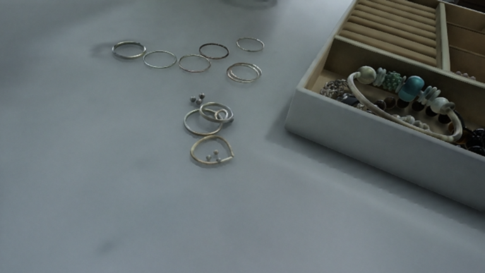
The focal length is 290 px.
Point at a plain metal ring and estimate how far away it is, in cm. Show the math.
Pixel: (137, 43)
Endpoints: (112, 50), (146, 50)
Size in pixels = 146 - 112 = 34 px
Physical size ≈ 2.0 cm
Distance = focal length · physical size / size in pixels = 290 · 2.0 / 34 = 17.1 cm
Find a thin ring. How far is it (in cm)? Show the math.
Pixel: (191, 152)
Endpoints: (191, 157), (229, 144)
Size in pixels = √((229 - 191)² + (157 - 144)²) = 40 px
Physical size ≈ 1.8 cm
Distance = focal length · physical size / size in pixels = 290 · 1.8 / 40 = 13.1 cm
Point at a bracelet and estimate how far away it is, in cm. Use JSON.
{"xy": [384, 104], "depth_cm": 15.7}
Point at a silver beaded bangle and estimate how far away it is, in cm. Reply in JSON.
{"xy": [364, 75], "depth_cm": 16.1}
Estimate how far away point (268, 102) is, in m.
0.163
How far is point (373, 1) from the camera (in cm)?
25.3
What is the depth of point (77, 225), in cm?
10.0
